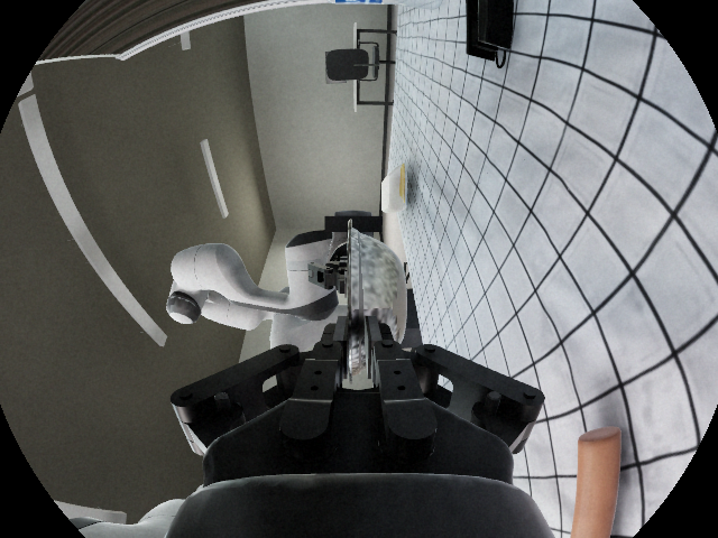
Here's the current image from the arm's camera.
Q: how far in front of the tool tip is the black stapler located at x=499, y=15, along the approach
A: 0.7 inches
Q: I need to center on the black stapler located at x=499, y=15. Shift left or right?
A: right
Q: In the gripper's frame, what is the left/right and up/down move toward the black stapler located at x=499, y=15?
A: right 4.7 inches, up 9.9 inches
